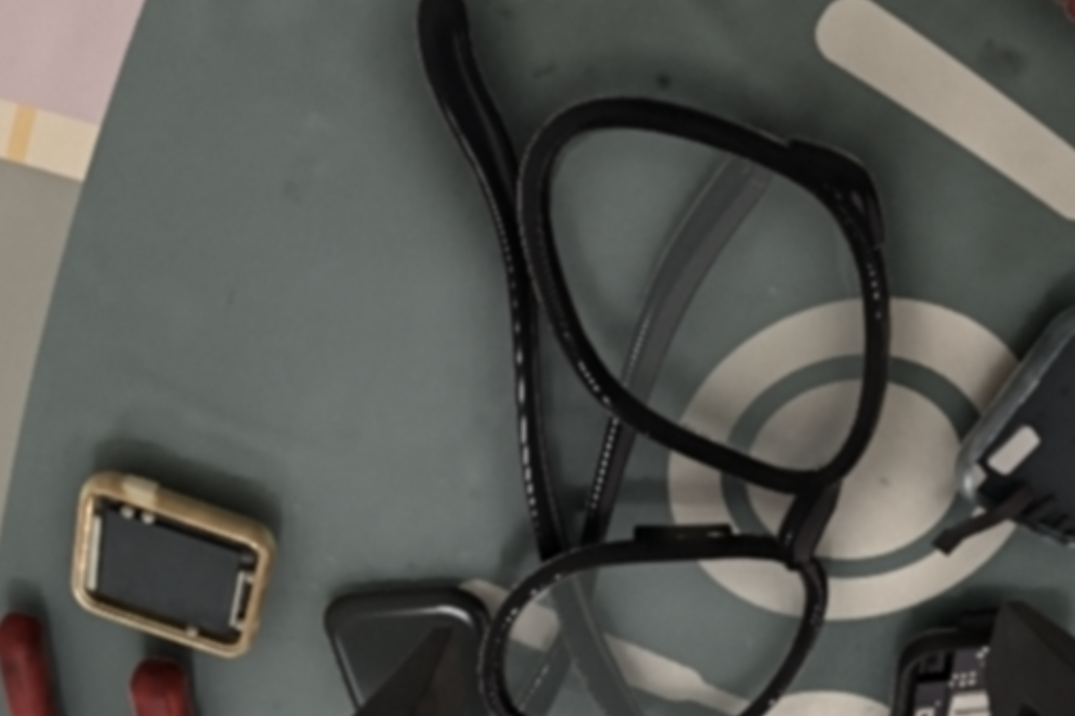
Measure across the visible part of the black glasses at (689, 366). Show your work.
Actual span ≈ 6.4 cm
Opposite edges: (514, 384), (891, 346)
Span in the image = √((891 − 514)² + (384 − 346)²) = 379 px
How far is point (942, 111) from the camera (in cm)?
15.8
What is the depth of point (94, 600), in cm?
20.6
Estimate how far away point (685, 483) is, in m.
0.199
